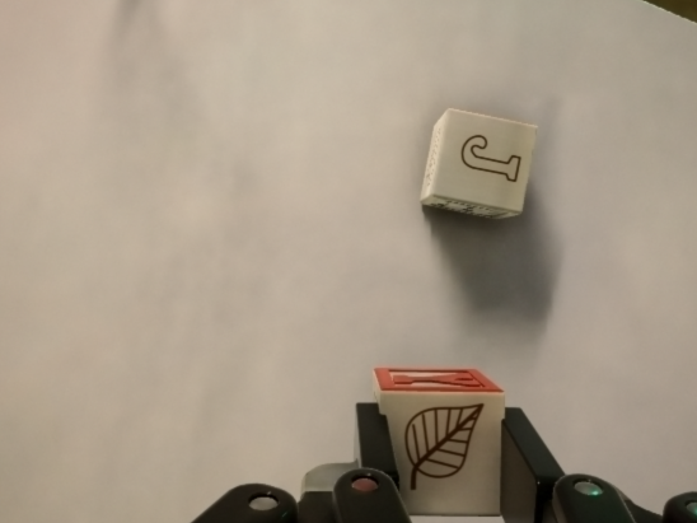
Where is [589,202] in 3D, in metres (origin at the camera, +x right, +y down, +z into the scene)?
(0.090, -0.022, 0.245)

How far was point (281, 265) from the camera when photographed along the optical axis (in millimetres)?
242

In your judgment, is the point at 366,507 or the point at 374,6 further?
the point at 374,6

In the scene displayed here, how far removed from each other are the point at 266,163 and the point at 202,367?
7.8 cm

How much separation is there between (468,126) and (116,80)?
5.13 inches

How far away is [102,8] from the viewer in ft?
0.786

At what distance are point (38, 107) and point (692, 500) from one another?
0.235 m

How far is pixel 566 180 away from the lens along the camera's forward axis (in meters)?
0.244

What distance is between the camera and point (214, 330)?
242 mm

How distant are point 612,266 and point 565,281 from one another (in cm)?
1.9

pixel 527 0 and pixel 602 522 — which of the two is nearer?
pixel 602 522

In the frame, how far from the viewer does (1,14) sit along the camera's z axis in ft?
0.784

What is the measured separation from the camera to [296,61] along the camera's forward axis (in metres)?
0.242

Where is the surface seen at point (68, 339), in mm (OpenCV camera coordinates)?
(-102, 28, 241)

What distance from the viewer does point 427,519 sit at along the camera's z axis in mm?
245

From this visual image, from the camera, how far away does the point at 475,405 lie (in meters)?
0.159

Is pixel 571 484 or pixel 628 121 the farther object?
pixel 628 121
